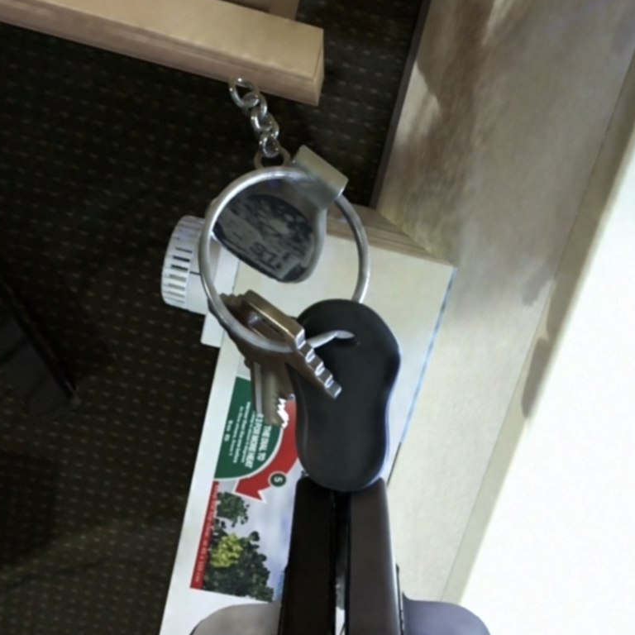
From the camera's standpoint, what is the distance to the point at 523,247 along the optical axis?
0.23 meters

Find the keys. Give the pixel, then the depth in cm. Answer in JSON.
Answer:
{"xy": [355, 418], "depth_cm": 8.8}

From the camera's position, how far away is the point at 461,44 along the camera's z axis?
1.483ft

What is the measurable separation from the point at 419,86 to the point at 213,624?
655mm

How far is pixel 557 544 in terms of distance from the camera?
17.2 cm

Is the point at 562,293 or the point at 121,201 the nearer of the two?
the point at 562,293

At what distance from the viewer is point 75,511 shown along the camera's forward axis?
3.428 ft

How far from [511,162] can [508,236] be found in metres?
0.04

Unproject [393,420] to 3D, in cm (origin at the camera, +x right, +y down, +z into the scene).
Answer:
(4.8, 6.4, 34.3)

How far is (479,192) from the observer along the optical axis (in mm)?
309

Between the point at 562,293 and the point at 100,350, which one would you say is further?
the point at 100,350

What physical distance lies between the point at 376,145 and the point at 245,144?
0.21 m

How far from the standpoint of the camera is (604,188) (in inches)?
5.80

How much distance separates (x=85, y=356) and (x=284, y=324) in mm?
972

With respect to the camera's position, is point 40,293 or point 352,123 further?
point 40,293

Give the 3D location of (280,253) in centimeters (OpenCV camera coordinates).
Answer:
(-0.8, -1.3, 11.5)

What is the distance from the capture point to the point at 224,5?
22.7 cm

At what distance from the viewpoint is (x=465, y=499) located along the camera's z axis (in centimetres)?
22.9
